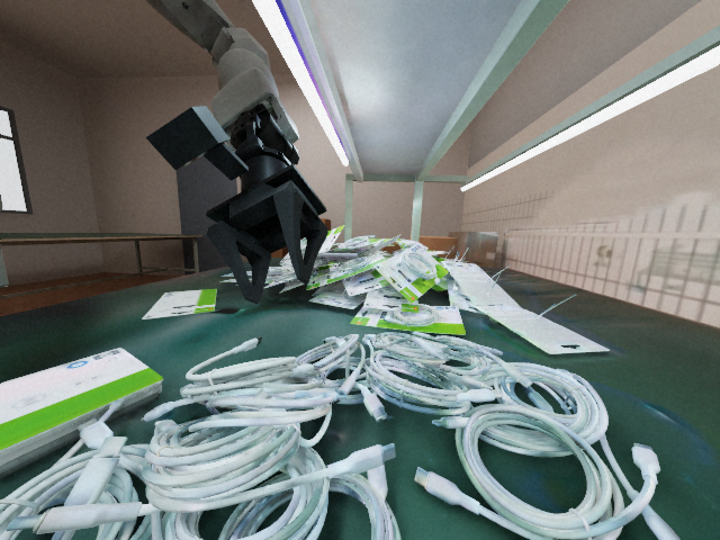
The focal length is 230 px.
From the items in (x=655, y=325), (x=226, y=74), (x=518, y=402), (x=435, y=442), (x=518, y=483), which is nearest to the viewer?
(x=518, y=483)

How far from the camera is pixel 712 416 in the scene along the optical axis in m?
0.210

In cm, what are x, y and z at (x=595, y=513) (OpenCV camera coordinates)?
(11.6, 12.0, 11.5)

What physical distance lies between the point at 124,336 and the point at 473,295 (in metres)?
0.581

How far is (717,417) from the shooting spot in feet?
0.686

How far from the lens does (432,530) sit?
12.3 centimetres

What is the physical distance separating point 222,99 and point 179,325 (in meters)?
0.340

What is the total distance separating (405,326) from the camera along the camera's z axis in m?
0.376

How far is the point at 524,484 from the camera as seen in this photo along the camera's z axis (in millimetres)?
147

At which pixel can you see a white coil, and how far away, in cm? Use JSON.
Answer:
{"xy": [602, 491], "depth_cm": 12.1}

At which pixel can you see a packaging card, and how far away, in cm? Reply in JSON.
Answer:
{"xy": [550, 331], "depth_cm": 35.9}

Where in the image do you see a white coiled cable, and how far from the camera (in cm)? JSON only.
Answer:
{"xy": [242, 374], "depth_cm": 15.1}

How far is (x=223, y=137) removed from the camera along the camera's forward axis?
0.178m

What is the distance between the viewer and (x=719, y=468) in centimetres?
16.2

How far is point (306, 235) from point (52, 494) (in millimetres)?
212

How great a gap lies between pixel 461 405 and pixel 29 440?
278 mm

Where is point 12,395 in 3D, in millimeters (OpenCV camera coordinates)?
(-259, 93, 174)

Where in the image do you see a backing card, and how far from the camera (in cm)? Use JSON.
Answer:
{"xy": [20, 419], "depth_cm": 15.3}

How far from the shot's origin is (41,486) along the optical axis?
4.37 inches

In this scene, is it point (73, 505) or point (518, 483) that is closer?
point (73, 505)

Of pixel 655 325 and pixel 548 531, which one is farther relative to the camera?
pixel 655 325
